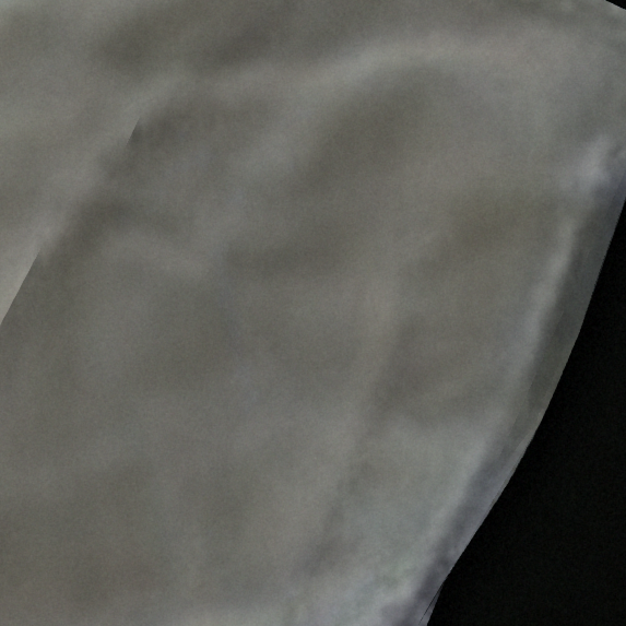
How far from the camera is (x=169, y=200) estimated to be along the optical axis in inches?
23.12

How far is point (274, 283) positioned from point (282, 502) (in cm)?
3.0

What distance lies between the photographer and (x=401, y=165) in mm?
590

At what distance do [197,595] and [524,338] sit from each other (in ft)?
0.182

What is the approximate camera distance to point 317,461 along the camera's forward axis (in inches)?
22.66

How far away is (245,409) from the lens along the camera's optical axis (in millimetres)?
579

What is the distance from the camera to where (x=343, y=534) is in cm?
57.2

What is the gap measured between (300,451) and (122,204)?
41 millimetres

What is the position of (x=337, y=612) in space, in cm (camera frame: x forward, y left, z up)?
(57.0, -0.3, -3.9)

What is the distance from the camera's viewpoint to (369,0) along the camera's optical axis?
0.596 m

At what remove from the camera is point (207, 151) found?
590mm

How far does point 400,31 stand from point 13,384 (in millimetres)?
71

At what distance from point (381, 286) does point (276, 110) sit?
0.028m

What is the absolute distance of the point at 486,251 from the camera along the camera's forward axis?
586 mm

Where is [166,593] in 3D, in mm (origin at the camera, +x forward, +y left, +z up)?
(571, 19, -36)

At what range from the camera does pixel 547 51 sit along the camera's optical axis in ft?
1.948

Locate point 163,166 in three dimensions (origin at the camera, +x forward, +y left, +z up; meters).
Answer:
(0.589, 0.020, 0.020)

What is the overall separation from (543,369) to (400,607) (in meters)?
0.037
